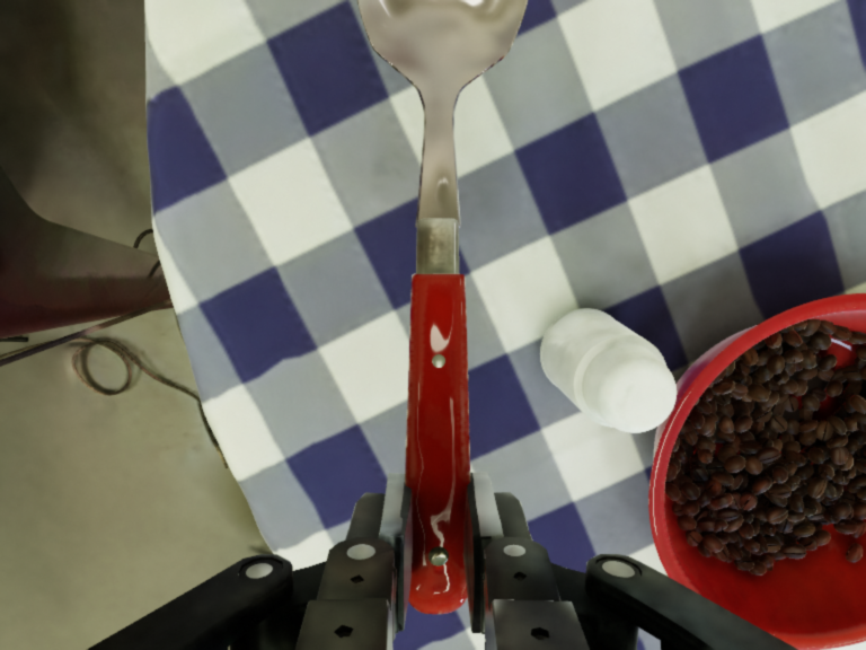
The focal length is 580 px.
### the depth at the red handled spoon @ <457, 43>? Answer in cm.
14.1 cm

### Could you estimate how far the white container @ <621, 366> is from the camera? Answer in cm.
21.5 cm

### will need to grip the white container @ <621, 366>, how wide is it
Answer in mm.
38 mm

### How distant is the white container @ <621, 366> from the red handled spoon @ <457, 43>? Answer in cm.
12.9 cm

